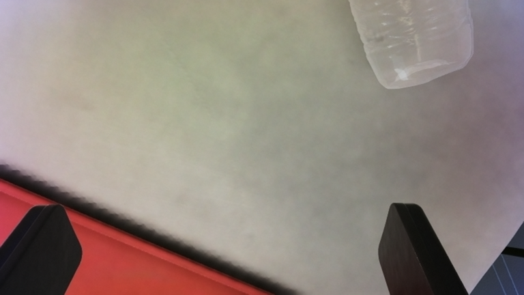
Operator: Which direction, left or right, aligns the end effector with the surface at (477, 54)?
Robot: right
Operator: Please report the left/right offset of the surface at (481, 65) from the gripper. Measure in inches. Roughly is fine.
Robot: 8 right
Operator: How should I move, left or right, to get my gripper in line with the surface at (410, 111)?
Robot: right
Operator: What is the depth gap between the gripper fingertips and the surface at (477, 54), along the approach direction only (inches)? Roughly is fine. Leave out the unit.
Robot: 8
